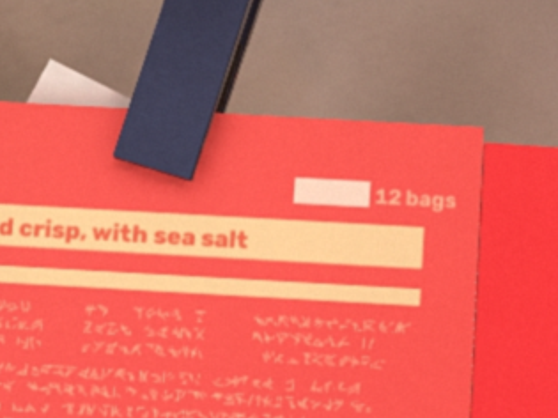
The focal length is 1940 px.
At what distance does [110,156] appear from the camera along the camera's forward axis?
24.94 inches

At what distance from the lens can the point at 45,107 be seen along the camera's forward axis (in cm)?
63.8

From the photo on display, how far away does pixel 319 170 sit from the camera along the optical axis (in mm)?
628

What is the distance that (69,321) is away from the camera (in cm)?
62.5

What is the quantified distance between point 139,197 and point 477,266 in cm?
11.1

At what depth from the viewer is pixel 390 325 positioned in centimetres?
61.7

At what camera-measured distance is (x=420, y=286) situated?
619 mm

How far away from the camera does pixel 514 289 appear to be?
618mm

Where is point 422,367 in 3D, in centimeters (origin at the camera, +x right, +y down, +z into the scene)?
(4.5, 5.0, 61.4)

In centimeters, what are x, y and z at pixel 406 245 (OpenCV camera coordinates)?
(4.1, 1.2, 62.2)

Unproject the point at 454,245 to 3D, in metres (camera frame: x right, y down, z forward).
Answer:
(0.056, 0.012, 0.621)

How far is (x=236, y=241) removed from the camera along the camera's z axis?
2.053 feet

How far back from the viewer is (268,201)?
62.7cm

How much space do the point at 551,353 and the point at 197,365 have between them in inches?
4.43
